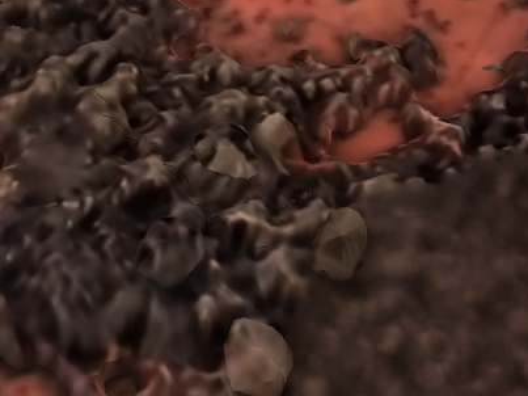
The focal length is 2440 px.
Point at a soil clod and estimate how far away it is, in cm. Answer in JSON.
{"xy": [249, 340], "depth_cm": 61.8}
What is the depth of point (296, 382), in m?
0.624
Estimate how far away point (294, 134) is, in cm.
66.0
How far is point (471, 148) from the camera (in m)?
0.664
